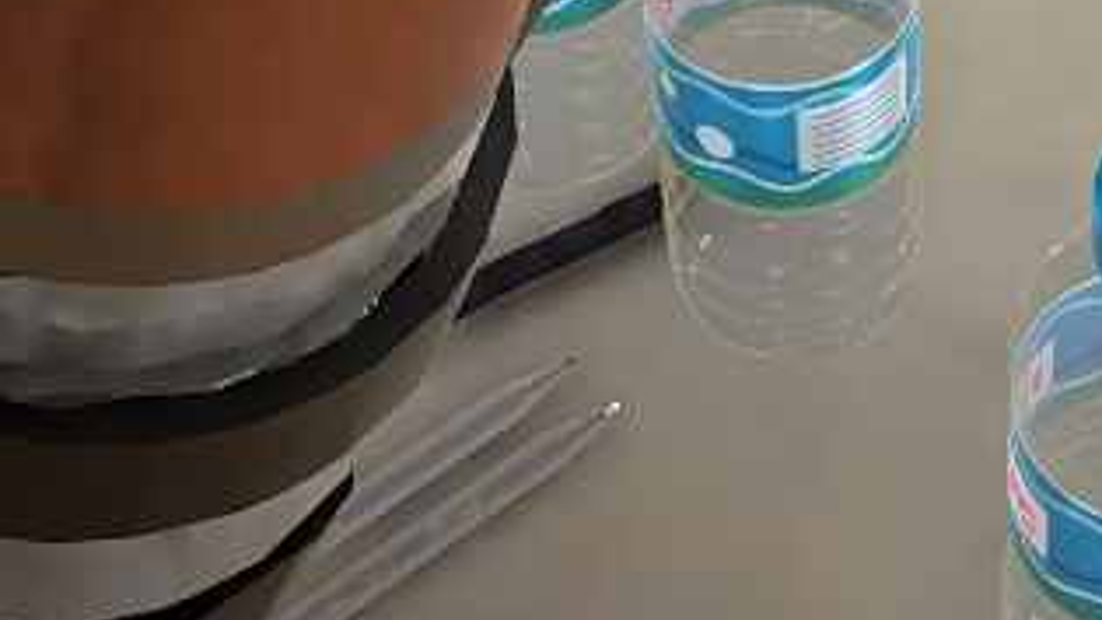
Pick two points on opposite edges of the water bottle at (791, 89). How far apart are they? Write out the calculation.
Real span ≈ 5.5 cm
Edge pixels: (654, 92), (919, 88)
Span in pixels = √((919 - 654)² + (92 - 88)²) = 265 px
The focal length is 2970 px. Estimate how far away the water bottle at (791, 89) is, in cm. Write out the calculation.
Depth = focal length · real span / span in pixels = 2970 · 5.5 / 265 = 61.6 cm
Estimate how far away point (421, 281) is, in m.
0.255
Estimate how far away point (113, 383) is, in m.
0.238
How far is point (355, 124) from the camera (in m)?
0.220
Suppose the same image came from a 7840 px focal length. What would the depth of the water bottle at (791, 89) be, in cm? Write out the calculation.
Depth = focal length · real span / span in pixels = 7840 · 5.5 / 265 = 162.7 cm
